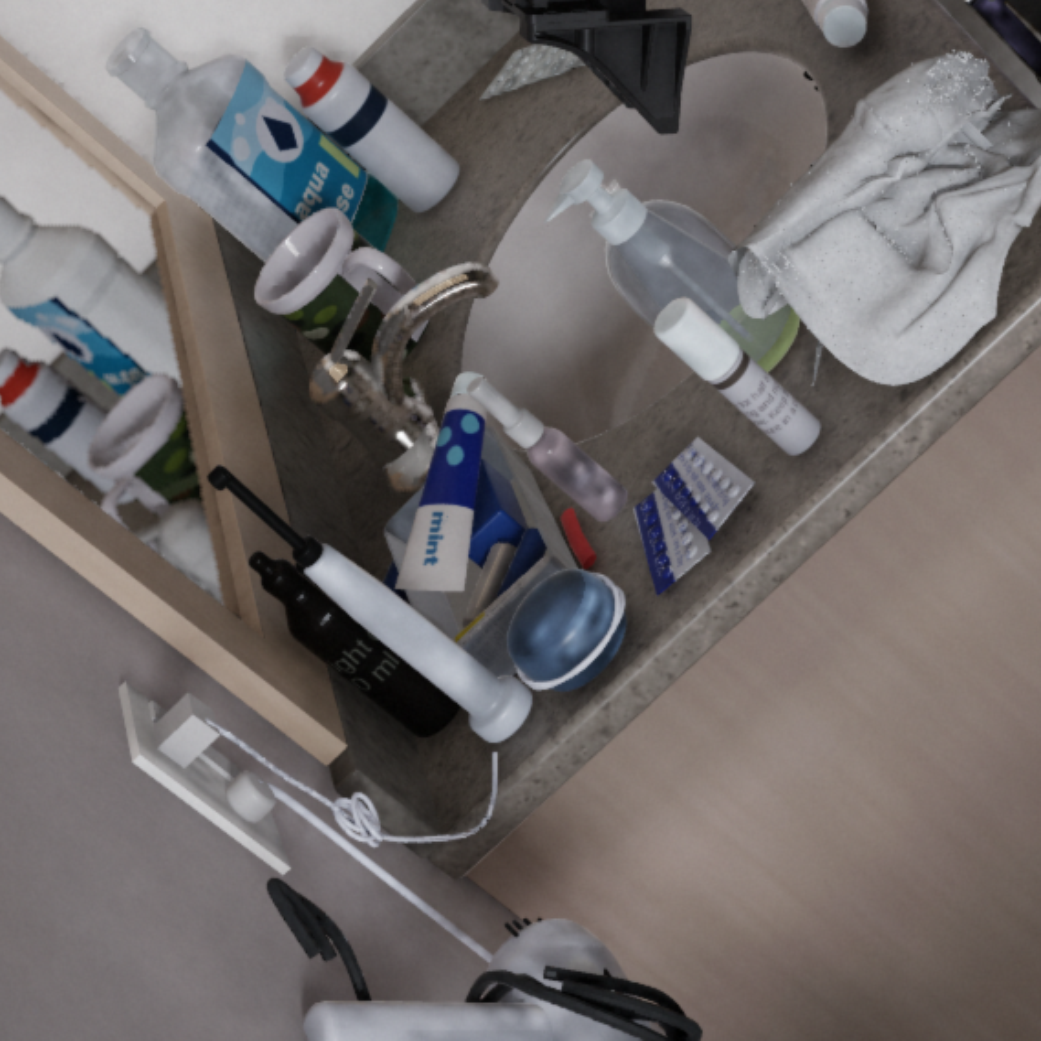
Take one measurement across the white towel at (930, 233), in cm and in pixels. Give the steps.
True size ≈ 13.6 cm
Endpoints: (829, 147), (998, 290)
Size in the image = √((998 - 829)² + (290 - 147)²) = 221 px
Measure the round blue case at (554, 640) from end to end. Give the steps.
True size ≈ 8.1 cm
Endpoints: (519, 676), (612, 583)
Size in the image = √((612 - 519)² + (676 - 583)²) = 132 px
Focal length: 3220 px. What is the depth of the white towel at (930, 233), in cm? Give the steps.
Depth = focal length · true size / size in the image = 3220 · 13.6 / 221 = 198.2 cm
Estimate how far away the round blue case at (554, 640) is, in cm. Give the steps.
Depth = focal length · true size / size in the image = 3220 · 8.1 / 132 = 197.6 cm
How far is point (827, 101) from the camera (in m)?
2.221
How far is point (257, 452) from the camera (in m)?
2.276
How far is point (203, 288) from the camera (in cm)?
250.6
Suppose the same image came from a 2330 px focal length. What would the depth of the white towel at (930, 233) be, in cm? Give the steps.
Depth = focal length · true size / size in the image = 2330 · 13.6 / 221 = 143.4 cm
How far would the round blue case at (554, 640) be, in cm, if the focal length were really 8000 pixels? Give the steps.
Depth = focal length · true size / size in the image = 8000 · 8.1 / 132 = 490.9 cm
